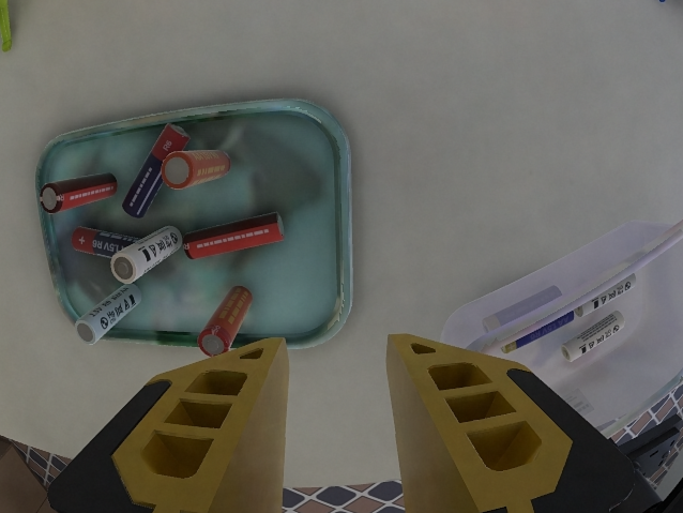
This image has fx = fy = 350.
- camera to the battery at pixel 224,326 distance pls
Answer in inches. Tell me briefly.
- I'd estimate 5.4 in.
- Answer this for the image: point 228,447 closer to the camera than point 254,267?
- yes
- What is the distance between the camera and point 105,153? Answer in inches. Tell me briefly.
- About 6.0 in from the camera.
- Where along the depth axis is point 292,260, counting from the camera? Answer in inches. Tell me briefly.
- The depth is 6.8 in.
- How far does point 316,327 lie from the point of view of this shot? Answer in inches. Tell me briefly.
- Roughly 7.2 in from the viewpoint.
- Distance of point 259,191 from the lens? Answer in inches. Tell me briefly.
- 6.4 in from the camera.
